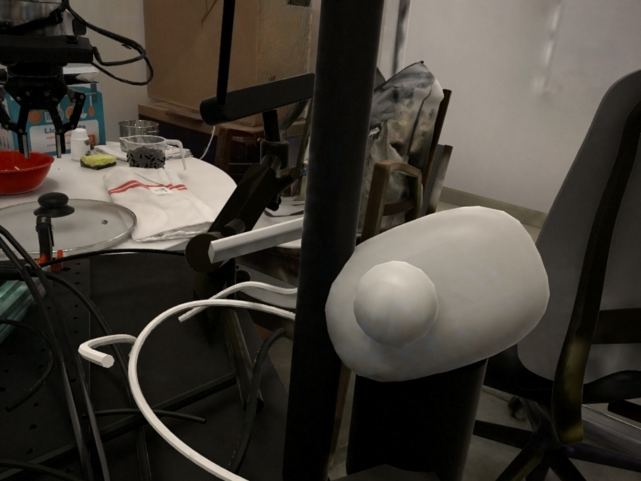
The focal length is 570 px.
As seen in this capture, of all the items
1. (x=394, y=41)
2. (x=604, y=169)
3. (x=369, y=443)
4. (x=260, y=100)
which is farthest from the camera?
(x=394, y=41)

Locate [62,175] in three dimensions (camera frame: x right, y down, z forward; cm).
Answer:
(-54.8, -13.9, 121.9)

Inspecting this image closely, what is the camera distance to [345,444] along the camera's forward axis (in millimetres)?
1591

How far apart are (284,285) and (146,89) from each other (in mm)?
979

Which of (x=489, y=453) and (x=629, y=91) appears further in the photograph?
(x=489, y=453)

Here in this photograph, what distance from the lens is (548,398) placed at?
1.267 m

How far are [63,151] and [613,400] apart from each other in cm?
120.1

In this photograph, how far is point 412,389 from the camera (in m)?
0.329

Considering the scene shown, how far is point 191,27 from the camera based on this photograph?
70.77 inches

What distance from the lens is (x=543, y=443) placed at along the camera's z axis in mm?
1390

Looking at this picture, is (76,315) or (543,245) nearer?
(76,315)

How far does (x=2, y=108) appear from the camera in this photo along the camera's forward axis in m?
0.831

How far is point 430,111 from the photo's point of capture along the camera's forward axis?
1.468 metres

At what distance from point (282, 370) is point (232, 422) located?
1475mm

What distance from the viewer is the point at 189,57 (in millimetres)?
1840

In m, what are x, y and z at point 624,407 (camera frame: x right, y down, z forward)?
(0.661, 0.363, 1.250)

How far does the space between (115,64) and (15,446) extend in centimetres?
52.8

